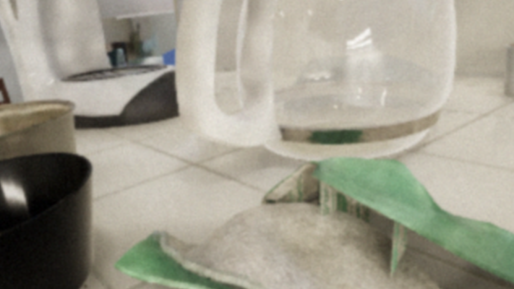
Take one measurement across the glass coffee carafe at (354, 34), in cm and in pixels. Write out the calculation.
Physical size ~ 16.5 cm
Endpoints: (176, 43), (455, 29)
Apparent size = sqrt((455 - 176)**2 + (43 - 29)**2) = 279 px
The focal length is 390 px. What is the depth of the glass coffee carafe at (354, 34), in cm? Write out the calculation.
Distance from the camera = focal length * physical size / apparent size = 390 * 16.5 / 279 = 23.1 cm
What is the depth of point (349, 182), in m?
0.144
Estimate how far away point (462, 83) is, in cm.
44.5
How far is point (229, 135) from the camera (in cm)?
24.5
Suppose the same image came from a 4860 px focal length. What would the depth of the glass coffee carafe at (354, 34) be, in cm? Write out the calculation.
Distance from the camera = focal length * physical size / apparent size = 4860 * 16.5 / 279 = 287.4 cm
